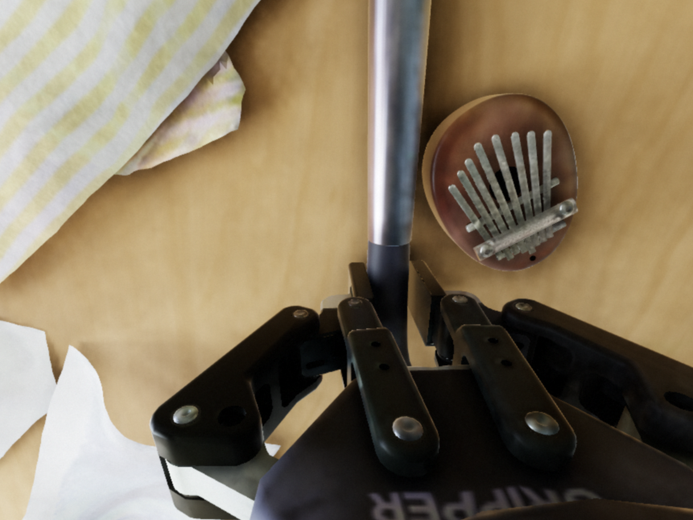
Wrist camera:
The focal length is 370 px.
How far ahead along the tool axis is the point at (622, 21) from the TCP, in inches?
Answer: 0.2 inches
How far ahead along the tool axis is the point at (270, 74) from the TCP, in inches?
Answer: 0.2 inches
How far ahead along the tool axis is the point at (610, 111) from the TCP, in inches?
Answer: 0.2 inches
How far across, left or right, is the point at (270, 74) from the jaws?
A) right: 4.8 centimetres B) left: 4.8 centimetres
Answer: B
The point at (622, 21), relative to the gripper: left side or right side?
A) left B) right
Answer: B
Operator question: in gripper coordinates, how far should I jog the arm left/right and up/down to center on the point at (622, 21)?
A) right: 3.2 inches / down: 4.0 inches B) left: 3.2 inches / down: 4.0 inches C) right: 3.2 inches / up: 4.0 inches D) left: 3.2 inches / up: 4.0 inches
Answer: C
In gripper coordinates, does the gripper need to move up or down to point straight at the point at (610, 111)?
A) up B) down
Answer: A
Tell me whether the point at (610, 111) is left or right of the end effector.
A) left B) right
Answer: B
